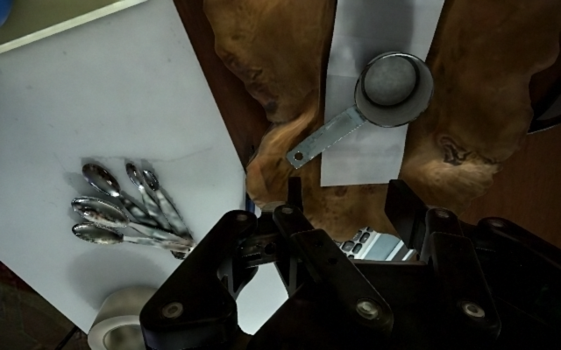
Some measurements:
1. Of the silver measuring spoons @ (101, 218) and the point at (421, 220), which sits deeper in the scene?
the silver measuring spoons @ (101, 218)
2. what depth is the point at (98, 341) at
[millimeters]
approximately 348 millimeters
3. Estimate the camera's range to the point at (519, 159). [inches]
approximately 12.0 inches
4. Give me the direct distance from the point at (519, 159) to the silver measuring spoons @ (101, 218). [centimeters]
approximately 43.3 centimeters
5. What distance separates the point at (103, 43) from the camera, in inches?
approximately 8.7 inches
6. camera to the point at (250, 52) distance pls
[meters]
approximately 0.188 meters
